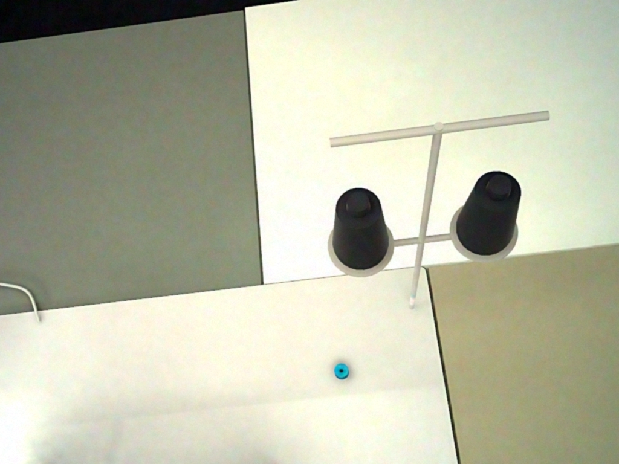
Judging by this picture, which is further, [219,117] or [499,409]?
[219,117]

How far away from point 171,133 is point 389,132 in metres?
0.716

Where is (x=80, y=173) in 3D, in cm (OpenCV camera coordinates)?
(-39.4, -10.0, 120.2)

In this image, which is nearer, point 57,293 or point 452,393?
point 452,393

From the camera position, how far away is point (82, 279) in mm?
1125

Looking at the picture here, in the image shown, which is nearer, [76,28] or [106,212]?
[106,212]

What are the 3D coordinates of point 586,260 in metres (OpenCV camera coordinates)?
(0.418, 0.043, 1.054)

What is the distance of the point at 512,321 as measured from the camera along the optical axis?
3.373 ft

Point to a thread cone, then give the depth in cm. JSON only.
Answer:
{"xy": [496, 212], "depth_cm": 69.1}

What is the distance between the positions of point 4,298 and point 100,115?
0.356 m

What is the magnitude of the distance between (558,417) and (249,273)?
0.497 m

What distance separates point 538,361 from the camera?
3.290 feet

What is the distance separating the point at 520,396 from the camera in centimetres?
98.7

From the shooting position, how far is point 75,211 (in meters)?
1.175

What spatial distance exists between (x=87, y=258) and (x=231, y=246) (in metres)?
0.237

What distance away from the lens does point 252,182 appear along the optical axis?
1165mm

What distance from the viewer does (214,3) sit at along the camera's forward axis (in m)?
2.258

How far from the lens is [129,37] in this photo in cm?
130.7
